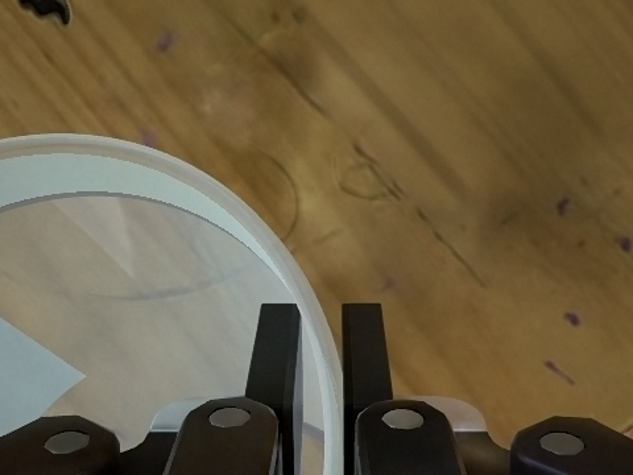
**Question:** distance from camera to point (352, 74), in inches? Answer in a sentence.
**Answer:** Relative to the camera, point (352, 74) sits at a depth of 13.1 in.

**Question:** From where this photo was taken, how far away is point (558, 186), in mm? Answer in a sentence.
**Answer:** The camera is separated from point (558, 186) by 327 mm.

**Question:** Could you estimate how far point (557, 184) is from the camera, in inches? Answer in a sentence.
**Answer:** The z-distance from the camera to point (557, 184) is 12.9 in.

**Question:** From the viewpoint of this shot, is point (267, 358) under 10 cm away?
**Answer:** no

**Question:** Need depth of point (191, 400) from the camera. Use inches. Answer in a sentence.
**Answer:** The distance between the lens and point (191, 400) is 5.3 in.

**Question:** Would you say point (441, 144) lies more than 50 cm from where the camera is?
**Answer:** no

